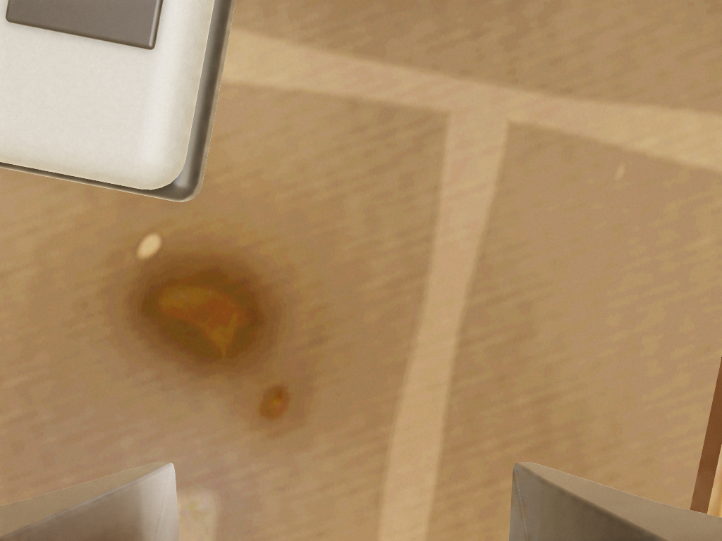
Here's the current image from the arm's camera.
the spot at pixel column 1, row 158 or the spot at pixel column 166, row 532 nearer to camera
Answer: The spot at pixel column 166, row 532
As seen in the photo, which lies farther from the camera: the spot at pixel column 528, row 513 or the spot at pixel column 32, row 40?
Answer: The spot at pixel column 32, row 40
The spot at pixel column 604, row 501 closer than 150 mm to the lens? Answer yes or no.
Answer: Yes
What's the camera depth reading for the spot at pixel column 147, row 489, in millimetres?
Answer: 94 mm
Depth reading at the spot at pixel column 113, row 160, in millimetres?
Answer: 834 mm
